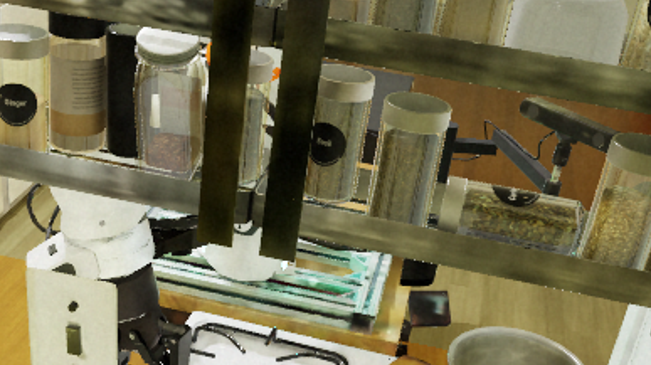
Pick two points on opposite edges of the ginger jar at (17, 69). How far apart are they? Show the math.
Real size ≈ 8.6 cm
Opposite edges: (17, 23), (17, 146)
Size in pixels = 146 − 23 = 123 px
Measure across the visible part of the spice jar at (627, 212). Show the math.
Real size ≈ 8.4 cm
Opposite edges: (612, 264), (650, 136)
Size in pixels = √((650 − 612)² + (264 − 136)²) = 134 px
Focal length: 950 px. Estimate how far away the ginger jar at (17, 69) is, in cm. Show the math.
Depth = focal length × real size ÷ size in pixels = 950 × 8.6 ÷ 123 = 66.4 cm
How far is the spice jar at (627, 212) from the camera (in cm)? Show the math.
Depth = focal length × real size ÷ size in pixels = 950 × 8.4 ÷ 134 = 59.6 cm
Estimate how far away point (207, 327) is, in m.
1.35
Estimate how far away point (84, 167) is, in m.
0.67
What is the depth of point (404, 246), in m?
0.64
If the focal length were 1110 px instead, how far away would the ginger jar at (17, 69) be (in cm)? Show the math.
Depth = focal length × real size ÷ size in pixels = 1110 × 8.6 ÷ 123 = 77.6 cm
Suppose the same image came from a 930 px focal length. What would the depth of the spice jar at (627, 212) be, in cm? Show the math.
Depth = focal length × real size ÷ size in pixels = 930 × 8.4 ÷ 134 = 58.3 cm
